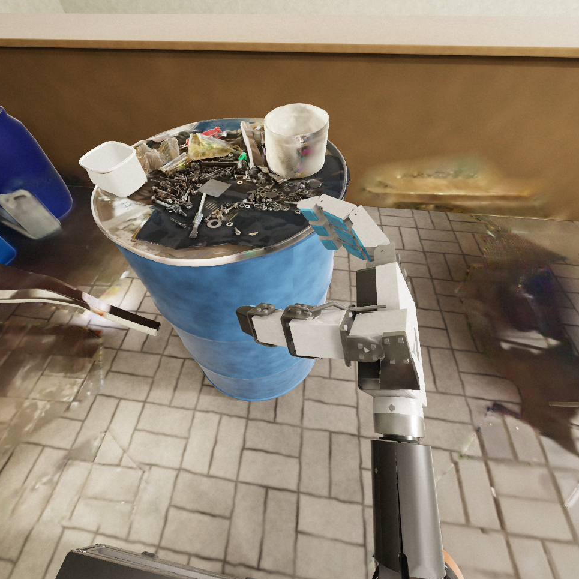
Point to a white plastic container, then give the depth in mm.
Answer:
(128, 176), 592 mm

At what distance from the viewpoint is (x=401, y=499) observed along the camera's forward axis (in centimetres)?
19.6

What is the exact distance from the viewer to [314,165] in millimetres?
625

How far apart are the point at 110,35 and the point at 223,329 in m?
1.818

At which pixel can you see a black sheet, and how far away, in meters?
(263,221), 0.549 meters

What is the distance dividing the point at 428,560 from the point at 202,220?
568 millimetres

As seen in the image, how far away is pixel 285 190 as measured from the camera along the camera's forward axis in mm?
621

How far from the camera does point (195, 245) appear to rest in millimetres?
508

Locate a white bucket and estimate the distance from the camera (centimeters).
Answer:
(292, 129), 69.1 centimeters

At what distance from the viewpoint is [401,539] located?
0.187 meters

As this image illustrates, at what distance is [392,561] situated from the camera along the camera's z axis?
0.184 m

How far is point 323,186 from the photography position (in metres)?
0.620

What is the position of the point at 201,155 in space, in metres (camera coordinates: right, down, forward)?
(-0.225, -0.345, 0.706)

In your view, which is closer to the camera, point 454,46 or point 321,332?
point 321,332

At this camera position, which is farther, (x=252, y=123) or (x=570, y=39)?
(x=570, y=39)

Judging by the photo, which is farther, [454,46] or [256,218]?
[454,46]

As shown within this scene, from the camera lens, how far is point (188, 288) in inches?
21.88

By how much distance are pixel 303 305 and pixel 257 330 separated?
0.053 metres

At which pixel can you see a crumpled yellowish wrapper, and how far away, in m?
[222, 148], 0.706 m

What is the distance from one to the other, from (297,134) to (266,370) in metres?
0.715

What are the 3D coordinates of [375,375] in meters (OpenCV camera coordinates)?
(0.067, 0.067, 0.216)
